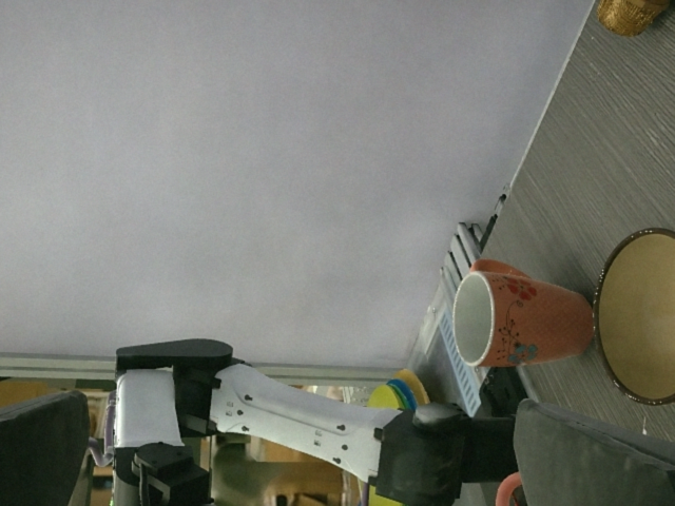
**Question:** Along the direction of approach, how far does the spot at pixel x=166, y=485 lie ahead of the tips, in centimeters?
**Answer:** 17.4 centimeters.

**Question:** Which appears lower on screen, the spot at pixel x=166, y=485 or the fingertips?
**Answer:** The spot at pixel x=166, y=485.

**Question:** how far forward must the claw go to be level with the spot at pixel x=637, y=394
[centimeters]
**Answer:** 19.9 centimeters.

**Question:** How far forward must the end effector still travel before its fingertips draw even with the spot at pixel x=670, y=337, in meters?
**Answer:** 0.246 meters.

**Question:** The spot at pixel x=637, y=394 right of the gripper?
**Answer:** Yes.

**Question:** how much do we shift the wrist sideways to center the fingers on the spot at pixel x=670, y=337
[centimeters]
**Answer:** Right 23.9 centimeters.

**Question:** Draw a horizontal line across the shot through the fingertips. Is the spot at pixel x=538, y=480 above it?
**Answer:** No.

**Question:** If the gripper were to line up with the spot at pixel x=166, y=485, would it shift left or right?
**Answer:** Left.

